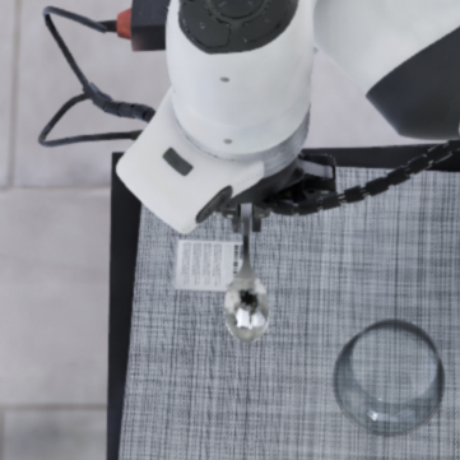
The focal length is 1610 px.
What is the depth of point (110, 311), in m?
1.39
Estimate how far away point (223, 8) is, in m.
0.90
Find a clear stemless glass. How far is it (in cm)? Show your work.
Location: (395, 354)
Endpoints: (364, 329), (415, 430)
Span in the image = sqrt((415 - 364)^2 + (430 - 329)^2) = 113 px
Real span ≈ 9.2 cm
Distance from the camera = focal length * real span / span in the image = 1610 * 9.2 / 113 = 131.1 cm
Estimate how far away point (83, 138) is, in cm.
108.0
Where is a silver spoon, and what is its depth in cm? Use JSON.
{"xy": [252, 306], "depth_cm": 120.2}
